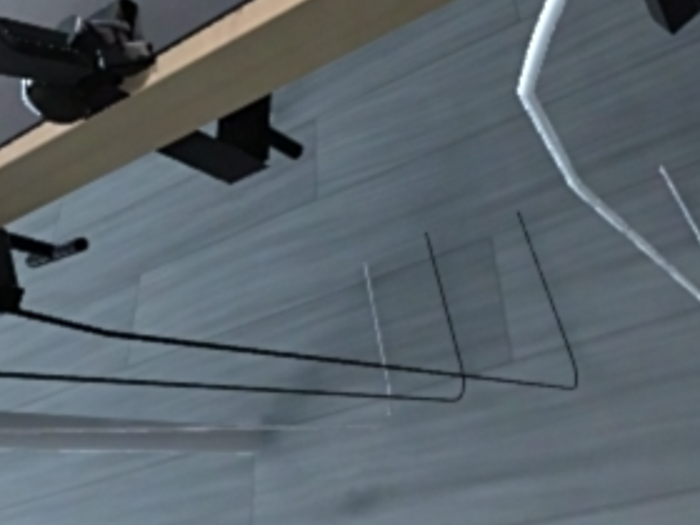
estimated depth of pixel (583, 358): 32.3 in
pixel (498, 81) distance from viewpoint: 40.2 in
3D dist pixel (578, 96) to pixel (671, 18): 32.9 in
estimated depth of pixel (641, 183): 32.1 in
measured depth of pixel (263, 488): 43.7 in
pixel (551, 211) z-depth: 35.4 in
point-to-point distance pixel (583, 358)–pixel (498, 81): 19.1 in
